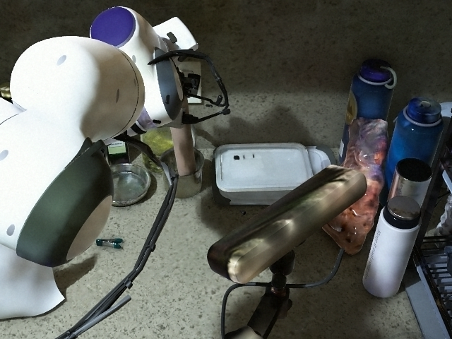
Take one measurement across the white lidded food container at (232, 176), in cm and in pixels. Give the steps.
Physical span ~ 23.1 cm
Opposite edges: (215, 168), (310, 165)
Apparent span = sqrt((310 - 215)**2 + (168 - 165)**2) = 95 px
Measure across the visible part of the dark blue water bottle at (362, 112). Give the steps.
Physical span ~ 9.3 cm
Opposite edges: (346, 108), (386, 118)
Apparent span = sqrt((386 - 346)**2 + (118 - 108)**2) = 41 px
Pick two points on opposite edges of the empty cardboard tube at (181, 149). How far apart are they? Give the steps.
Physical span ~ 4.1 cm
Opposite edges: (174, 151), (193, 148)
Apparent span = sqrt((193 - 174)**2 + (151 - 148)**2) = 19 px
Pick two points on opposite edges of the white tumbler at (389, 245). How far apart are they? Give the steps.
Physical span ~ 7.1 cm
Opposite edges: (372, 240), (410, 252)
Apparent span = sqrt((410 - 372)**2 + (252 - 240)**2) = 40 px
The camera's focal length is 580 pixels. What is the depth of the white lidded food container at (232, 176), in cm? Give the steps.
Depth = focal length * physical span / apparent span = 580 * 23.1 / 95 = 141.0 cm
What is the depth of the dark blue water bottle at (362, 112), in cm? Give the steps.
Depth = focal length * physical span / apparent span = 580 * 9.3 / 41 = 131.6 cm
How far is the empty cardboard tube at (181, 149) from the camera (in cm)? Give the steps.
Depth = focal length * physical span / apparent span = 580 * 4.1 / 19 = 125.2 cm
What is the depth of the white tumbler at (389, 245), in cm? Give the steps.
Depth = focal length * physical span / apparent span = 580 * 7.1 / 40 = 103.0 cm
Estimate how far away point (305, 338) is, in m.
1.085
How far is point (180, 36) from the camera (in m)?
0.963
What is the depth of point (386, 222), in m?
1.039
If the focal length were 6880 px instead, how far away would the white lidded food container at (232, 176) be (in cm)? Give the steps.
Depth = focal length * physical span / apparent span = 6880 * 23.1 / 95 = 1672.9 cm
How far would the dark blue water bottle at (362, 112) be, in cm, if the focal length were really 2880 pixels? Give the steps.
Depth = focal length * physical span / apparent span = 2880 * 9.3 / 41 = 653.3 cm
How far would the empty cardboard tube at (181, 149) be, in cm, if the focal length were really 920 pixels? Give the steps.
Depth = focal length * physical span / apparent span = 920 * 4.1 / 19 = 198.5 cm
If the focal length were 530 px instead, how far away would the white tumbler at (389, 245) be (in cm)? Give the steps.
Depth = focal length * physical span / apparent span = 530 * 7.1 / 40 = 94.1 cm
